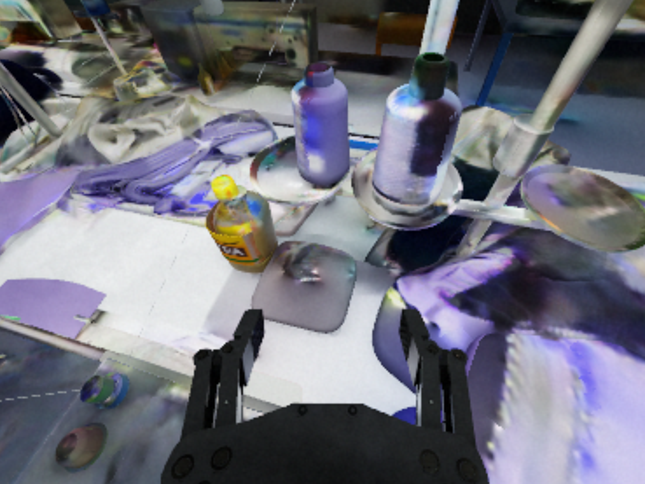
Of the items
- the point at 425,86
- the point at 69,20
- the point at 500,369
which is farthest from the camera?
the point at 69,20

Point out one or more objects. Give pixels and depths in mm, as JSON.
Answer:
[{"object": "thread stand", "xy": [556, 201], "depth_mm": 291}, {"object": "lilac thread cone", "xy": [320, 152], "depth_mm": 277}]

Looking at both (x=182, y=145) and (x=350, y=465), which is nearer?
(x=350, y=465)

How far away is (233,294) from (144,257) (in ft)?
0.686

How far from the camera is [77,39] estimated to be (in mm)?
1344

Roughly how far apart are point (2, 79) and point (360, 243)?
980mm

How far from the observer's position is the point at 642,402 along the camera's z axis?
0.263 metres

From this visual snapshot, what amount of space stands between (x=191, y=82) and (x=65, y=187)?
59.0 cm

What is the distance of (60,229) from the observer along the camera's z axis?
0.633 meters

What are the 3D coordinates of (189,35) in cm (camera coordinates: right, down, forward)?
(-43.4, -68.8, 88.4)

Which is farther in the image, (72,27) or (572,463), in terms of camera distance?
(72,27)

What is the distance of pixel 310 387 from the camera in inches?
16.90

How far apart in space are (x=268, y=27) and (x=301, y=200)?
0.833 m

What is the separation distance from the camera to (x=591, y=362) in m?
0.289

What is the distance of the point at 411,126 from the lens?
0.214 meters

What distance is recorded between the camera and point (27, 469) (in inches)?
8.28

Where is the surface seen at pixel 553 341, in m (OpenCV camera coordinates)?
(0.258, 0.108, 0.307)

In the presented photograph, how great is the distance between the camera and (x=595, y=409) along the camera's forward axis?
26.4 centimetres
